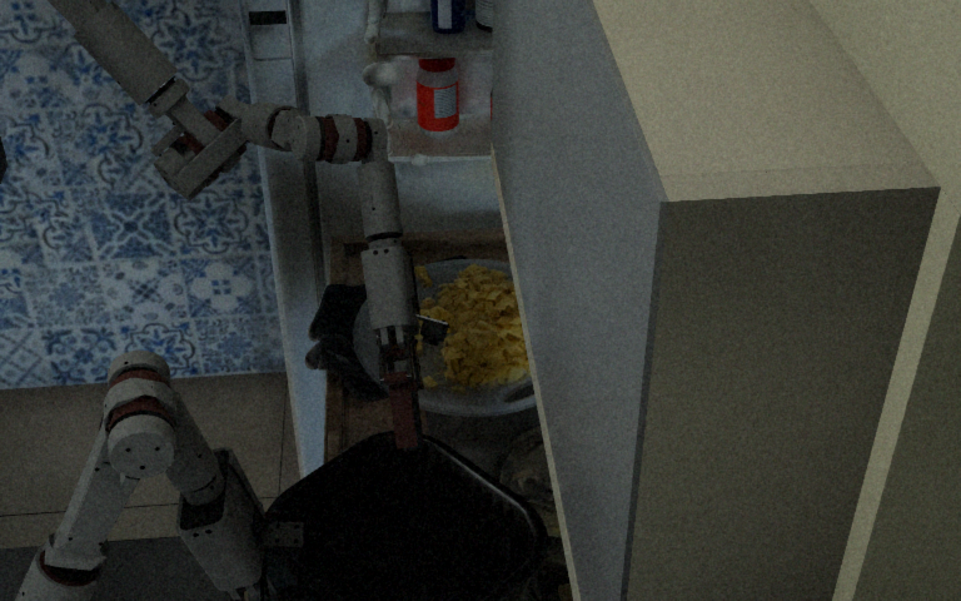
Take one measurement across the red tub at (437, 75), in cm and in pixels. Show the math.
Actual size ≈ 6.0 cm
Opposite edges: (416, 97), (459, 97)
Size in pixels = 459 - 416 = 43 px
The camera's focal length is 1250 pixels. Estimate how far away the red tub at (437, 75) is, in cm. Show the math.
Distance from the camera = focal length × actual size / size in pixels = 1250 × 6.0 / 43 = 174.4 cm
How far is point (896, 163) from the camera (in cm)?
47.0
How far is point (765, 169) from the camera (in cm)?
46.7
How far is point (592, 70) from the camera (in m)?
0.576
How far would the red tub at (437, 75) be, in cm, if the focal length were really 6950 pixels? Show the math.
Distance from the camera = focal length × actual size / size in pixels = 6950 × 6.0 / 43 = 969.8 cm
